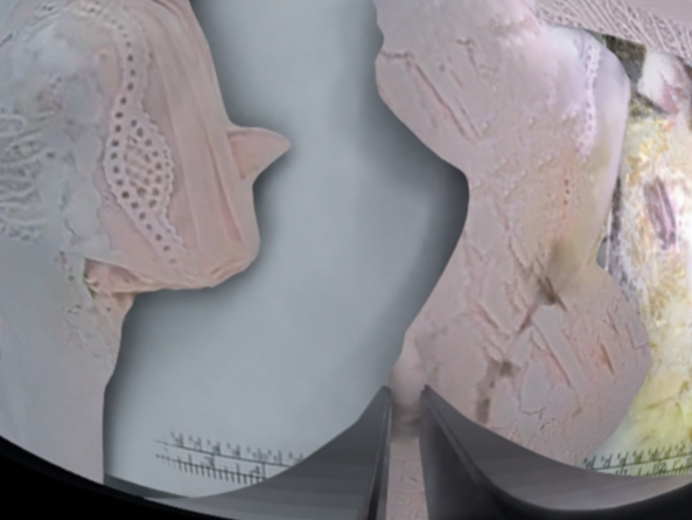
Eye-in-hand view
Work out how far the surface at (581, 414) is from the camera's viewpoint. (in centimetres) The surface at (581, 414) sits about 14.9 cm away.
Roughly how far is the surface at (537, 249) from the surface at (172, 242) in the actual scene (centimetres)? ~13.7 cm
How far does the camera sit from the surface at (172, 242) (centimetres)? 15.0 cm, roughly.
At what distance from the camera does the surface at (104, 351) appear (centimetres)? 16.4 cm from the camera.
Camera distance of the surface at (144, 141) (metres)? Roughly 0.137 m.
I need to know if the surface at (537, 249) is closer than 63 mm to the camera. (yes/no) No.
